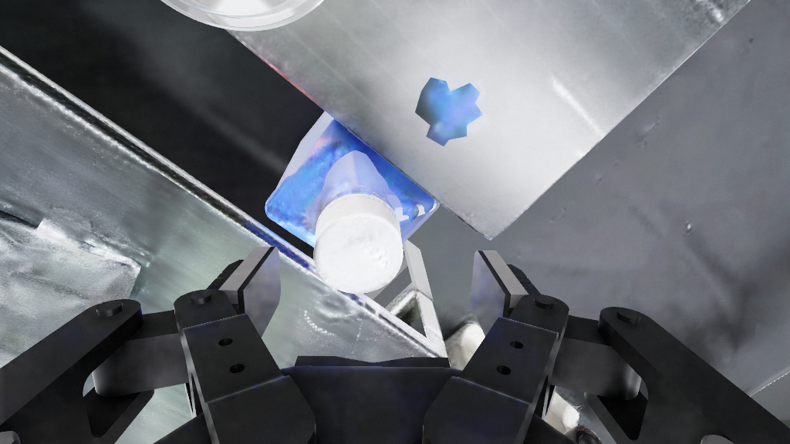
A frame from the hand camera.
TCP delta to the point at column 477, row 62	1.8 in right, 3.0 in up and 2.1 in forward
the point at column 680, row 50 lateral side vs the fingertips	right
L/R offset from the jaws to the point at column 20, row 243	6.4 in left
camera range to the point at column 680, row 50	7.3 in
